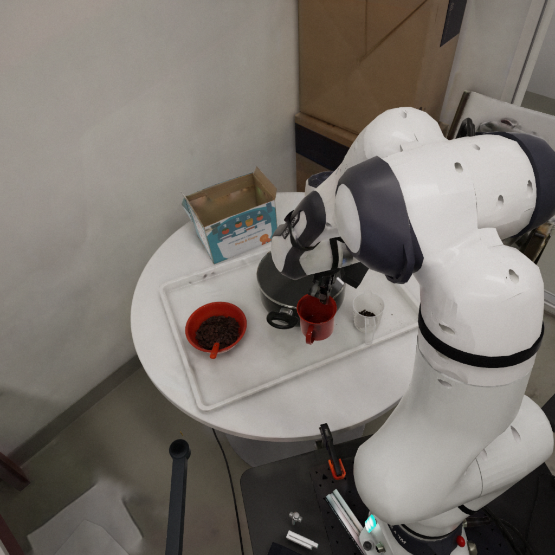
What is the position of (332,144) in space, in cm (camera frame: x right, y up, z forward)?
(22.9, 55.1, 196.8)

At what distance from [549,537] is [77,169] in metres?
1.47

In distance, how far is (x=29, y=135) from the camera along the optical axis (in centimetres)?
127.2

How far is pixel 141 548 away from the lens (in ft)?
5.38

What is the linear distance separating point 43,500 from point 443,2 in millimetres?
2201

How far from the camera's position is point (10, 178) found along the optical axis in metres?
1.29

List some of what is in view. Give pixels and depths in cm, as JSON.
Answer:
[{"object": "blue box", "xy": [246, 211], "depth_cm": 140.5}, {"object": "red bowl", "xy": [223, 309], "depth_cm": 131.0}, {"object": "clear measuring cup", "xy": [366, 324], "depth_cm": 119.7}, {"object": "red cup", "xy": [322, 328], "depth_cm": 107.5}, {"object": "black pot", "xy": [283, 313], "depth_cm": 121.2}]

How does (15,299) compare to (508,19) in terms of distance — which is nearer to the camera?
(15,299)

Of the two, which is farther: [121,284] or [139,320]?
[121,284]

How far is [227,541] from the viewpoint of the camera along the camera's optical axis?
5.382 ft

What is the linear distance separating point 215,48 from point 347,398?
3.942 ft

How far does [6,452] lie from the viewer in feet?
5.84

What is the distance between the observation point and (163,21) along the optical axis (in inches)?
54.92

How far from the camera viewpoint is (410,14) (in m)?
1.48

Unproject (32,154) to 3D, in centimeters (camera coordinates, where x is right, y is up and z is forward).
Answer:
(-67.5, 33.9, 130.2)

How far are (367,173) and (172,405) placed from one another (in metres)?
1.78

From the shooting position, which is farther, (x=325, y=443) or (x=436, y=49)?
(x=436, y=49)

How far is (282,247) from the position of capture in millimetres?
795
